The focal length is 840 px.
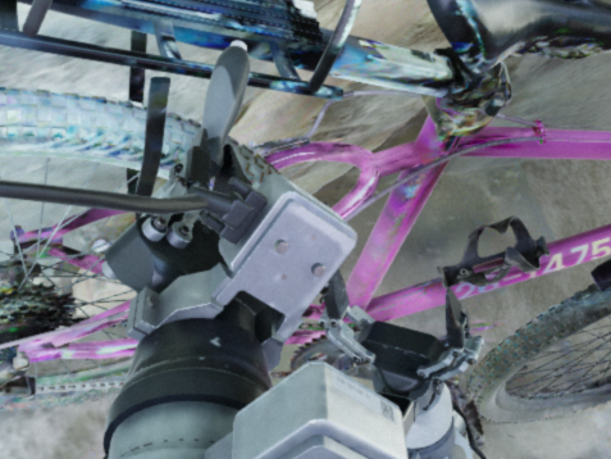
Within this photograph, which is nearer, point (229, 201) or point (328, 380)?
point (328, 380)

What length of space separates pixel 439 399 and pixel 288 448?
56.7 cm

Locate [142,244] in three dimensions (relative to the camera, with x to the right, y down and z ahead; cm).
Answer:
(-6.9, 0.6, 35.5)

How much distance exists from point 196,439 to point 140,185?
0.389 meters

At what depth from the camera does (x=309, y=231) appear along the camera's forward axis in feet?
1.095

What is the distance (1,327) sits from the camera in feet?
2.807

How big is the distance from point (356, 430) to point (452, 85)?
506 millimetres

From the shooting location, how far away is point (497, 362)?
1.320 meters

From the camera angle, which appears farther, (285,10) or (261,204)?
(285,10)

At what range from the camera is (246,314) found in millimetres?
355

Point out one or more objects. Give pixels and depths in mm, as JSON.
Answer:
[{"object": "bicycle", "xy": [278, 21], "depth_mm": 618}, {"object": "black bottle cage", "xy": [529, 263], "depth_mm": 1066}]

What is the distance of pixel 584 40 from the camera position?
69.6 centimetres

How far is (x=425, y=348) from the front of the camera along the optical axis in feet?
2.417

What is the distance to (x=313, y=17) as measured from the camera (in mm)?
640

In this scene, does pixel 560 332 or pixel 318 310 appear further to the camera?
pixel 560 332

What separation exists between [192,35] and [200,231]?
0.255 metres

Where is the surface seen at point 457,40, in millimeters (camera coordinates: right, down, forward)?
(108, -133, 595)

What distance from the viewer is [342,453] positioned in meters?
0.245
